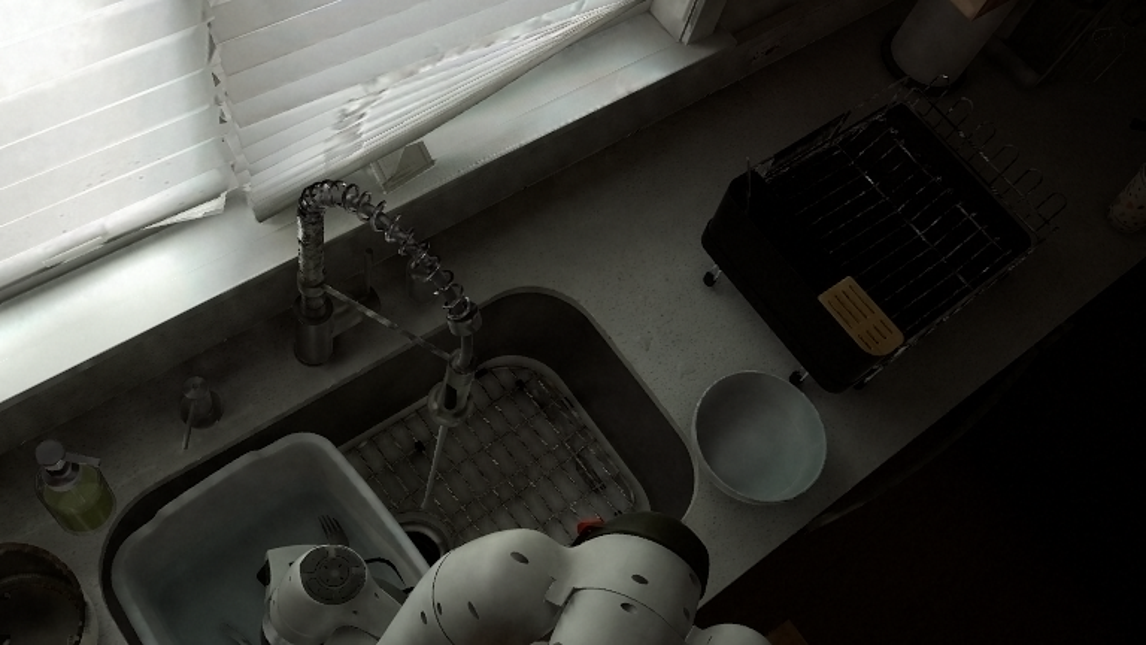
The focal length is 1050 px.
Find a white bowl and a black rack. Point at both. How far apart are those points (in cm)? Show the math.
White bowl: pixel (737, 430), depth ~ 143.8 cm
Black rack: pixel (761, 242), depth ~ 137.8 cm
Offset across the image ~ 25.4 cm
Depth offset = 143.8 - 137.8 = 6.0 cm
Total distance = sqrt(offset across the image**2 + depth offset**2) = sqrt(25.4**2 + 6.0**2) = 26.1 cm
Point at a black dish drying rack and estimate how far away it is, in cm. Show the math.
Location: (906, 220)
Edges: (805, 136), (945, 319)
Apparent size = sqrt((945 - 805)**2 + (319 - 136)**2) = 230 px
True size ~ 34.1 cm
Depth = focal length * true size / apparent size = 1050 * 34.1 / 230 = 155.7 cm
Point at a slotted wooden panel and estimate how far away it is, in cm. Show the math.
Location: (867, 317)
Edges: (832, 286), (891, 350)
Apparent size = sqrt((891 - 832)**2 + (350 - 286)**2) = 87 px
True size ~ 10.9 cm
Depth = focal length * true size / apparent size = 1050 * 10.9 / 87 = 131.6 cm
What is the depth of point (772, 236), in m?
1.452
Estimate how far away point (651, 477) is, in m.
1.580
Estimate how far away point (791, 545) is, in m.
2.366
